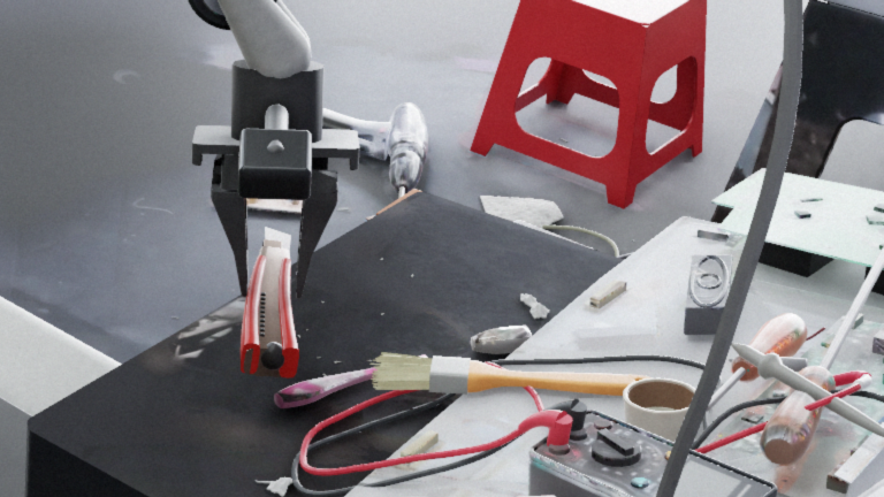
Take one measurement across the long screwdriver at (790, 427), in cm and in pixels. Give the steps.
Actual size ≈ 2.6 cm
Edge pixels: (771, 415), (811, 442)
Size in pixels = √((811 − 771)² + (442 − 415)²) = 48 px
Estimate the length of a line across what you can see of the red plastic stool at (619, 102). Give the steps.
Actual size ≈ 27.1 cm
Edge pixels: (487, 98), (703, 105)
Size in pixels = √((703 − 487)² + (105 − 98)²) = 216 px
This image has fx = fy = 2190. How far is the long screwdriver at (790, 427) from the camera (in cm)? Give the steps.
Distance = focal length × actual size ÷ size in pixels = 2190 × 2.6 ÷ 48 = 118.6 cm
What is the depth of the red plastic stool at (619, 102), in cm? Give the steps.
Distance = focal length × actual size ÷ size in pixels = 2190 × 27.1 ÷ 216 = 274.8 cm
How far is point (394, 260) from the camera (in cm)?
157.2
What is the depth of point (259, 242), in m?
2.411
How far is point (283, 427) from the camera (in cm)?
137.3
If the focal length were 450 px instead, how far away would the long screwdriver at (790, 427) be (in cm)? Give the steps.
Distance = focal length × actual size ÷ size in pixels = 450 × 2.6 ÷ 48 = 24.4 cm
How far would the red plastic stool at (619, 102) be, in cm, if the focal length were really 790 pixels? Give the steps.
Distance = focal length × actual size ÷ size in pixels = 790 × 27.1 ÷ 216 = 99.1 cm
